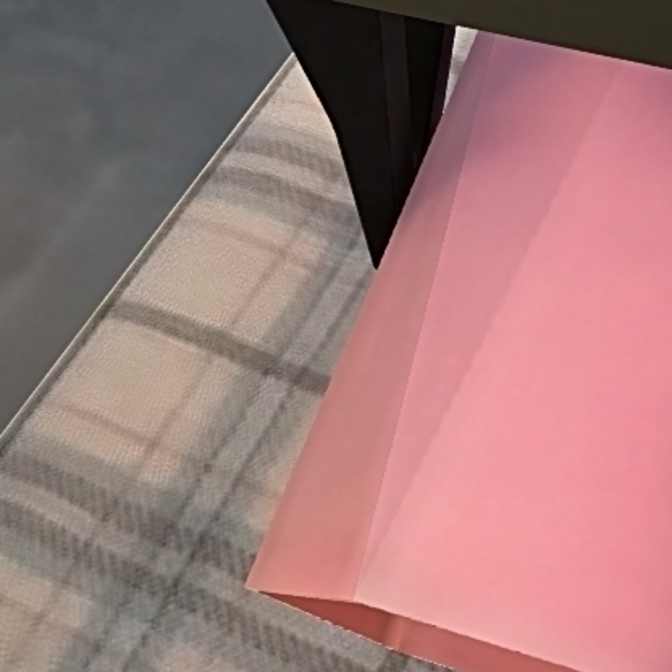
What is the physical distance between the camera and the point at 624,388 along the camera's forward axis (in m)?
0.18

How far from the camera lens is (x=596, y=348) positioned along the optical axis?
0.18 metres

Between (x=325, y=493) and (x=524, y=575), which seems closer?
(x=524, y=575)

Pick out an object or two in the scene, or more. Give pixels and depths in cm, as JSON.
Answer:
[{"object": "pink faceted cup", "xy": [645, 341], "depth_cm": 18.3}]

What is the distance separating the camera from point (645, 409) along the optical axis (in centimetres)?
18.0

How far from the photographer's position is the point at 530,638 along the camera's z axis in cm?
17.3

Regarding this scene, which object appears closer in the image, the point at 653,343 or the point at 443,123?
the point at 653,343

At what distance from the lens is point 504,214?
19.2 cm

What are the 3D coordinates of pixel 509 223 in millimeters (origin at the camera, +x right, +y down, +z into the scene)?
(21, -14, 191)

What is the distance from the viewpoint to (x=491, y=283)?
188mm

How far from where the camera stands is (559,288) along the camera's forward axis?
185 mm

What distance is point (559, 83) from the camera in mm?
198

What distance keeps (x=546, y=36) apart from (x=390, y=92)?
0.10 meters

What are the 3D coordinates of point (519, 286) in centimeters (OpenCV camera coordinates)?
(2.2, -0.6, 18.6)

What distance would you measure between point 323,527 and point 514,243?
1.65 inches

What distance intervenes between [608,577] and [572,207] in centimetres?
4.4
